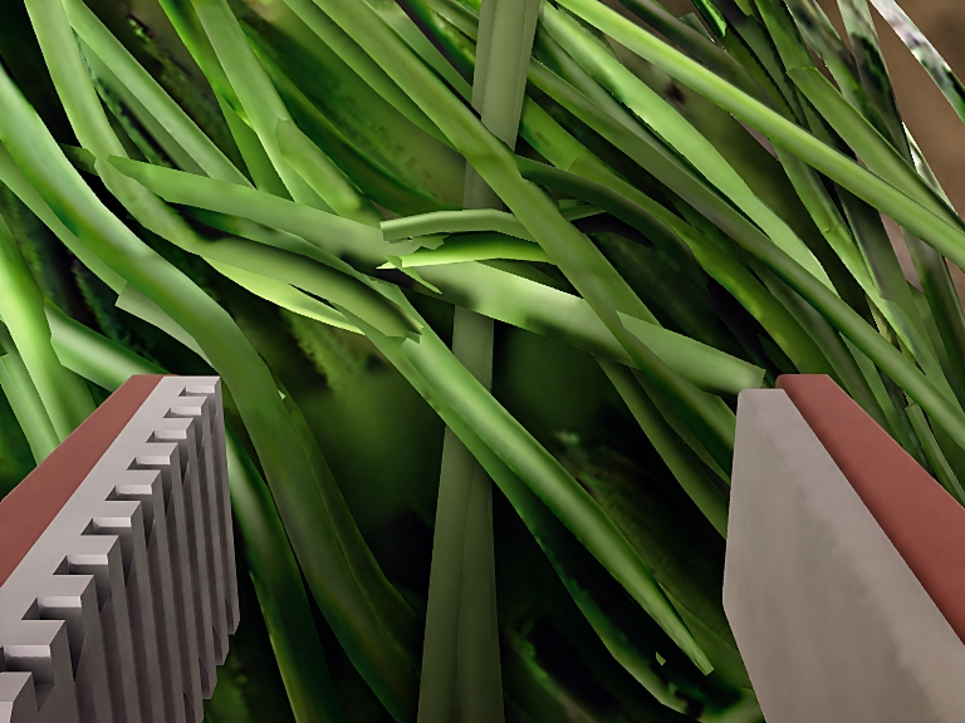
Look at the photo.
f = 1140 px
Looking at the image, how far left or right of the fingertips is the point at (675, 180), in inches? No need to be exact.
1 in to the right.
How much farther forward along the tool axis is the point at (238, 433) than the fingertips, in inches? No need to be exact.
2 in.
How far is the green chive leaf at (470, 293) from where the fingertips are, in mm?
62 mm.
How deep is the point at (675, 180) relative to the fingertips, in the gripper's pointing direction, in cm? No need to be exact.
7 cm.
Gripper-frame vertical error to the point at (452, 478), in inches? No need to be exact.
1 in down.
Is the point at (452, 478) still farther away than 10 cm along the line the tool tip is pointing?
No.
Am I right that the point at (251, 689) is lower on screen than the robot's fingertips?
Yes.
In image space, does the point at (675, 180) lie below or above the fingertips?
Above.
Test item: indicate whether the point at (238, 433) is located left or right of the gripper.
Left.
